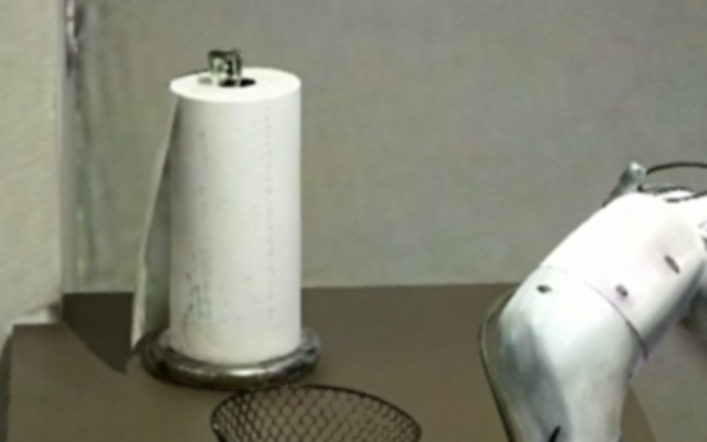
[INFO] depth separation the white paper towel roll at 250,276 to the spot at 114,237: 0.91 meters
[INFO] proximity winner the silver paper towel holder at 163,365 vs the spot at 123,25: the silver paper towel holder at 163,365
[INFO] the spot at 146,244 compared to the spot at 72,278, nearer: the spot at 146,244
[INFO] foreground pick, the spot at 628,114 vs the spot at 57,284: the spot at 57,284
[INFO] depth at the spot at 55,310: 3.36 meters
